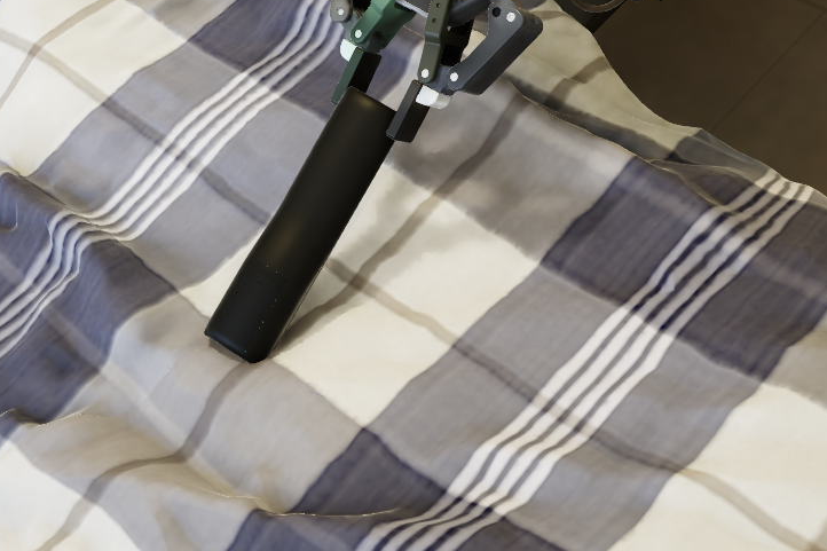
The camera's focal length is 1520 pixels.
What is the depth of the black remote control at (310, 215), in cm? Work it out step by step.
Real size ≈ 16.9 cm
Opposite edges: (231, 352), (378, 101)
Size in pixels = sqrt((378 - 231)^2 + (352 - 101)^2) = 291 px
Distance from the camera = focal length * real size / size in pixels = 1520 * 16.9 / 291 = 88.3 cm
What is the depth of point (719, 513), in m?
0.784
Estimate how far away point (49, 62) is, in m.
1.075
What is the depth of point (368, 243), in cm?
95.0
